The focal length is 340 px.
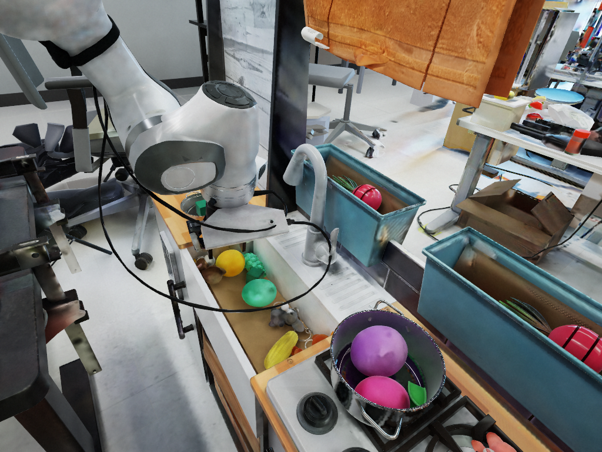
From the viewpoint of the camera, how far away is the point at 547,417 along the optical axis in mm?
378

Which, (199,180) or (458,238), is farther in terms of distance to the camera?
(458,238)

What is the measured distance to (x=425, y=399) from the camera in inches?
15.54

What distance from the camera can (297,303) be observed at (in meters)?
0.672

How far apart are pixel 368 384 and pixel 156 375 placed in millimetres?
898

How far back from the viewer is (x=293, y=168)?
626 millimetres

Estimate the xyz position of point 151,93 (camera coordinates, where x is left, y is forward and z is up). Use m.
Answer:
(0.199, 0.456, 0.177)

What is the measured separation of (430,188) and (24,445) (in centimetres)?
216.2

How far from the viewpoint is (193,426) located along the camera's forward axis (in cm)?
94.4

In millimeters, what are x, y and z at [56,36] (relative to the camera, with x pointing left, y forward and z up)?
(208, 290, 161)

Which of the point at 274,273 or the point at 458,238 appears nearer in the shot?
the point at 458,238

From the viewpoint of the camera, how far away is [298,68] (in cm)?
62.4

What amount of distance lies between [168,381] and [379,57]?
1.054m

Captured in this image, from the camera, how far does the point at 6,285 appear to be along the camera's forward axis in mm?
396

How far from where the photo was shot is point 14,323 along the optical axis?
0.356 metres

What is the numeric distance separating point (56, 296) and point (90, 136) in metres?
1.007

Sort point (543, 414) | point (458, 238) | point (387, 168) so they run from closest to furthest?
point (543, 414) → point (458, 238) → point (387, 168)

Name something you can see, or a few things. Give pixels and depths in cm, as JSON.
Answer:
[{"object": "tap spout", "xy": [296, 169], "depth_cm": 62.7}, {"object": "yellow rounded toy", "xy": [236, 261], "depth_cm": 71.4}, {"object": "stove knob", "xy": [318, 411], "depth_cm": 40.2}, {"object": "purple rounded toy", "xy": [384, 344], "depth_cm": 40.7}, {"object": "green rounded toy", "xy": [253, 290], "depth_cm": 64.4}]
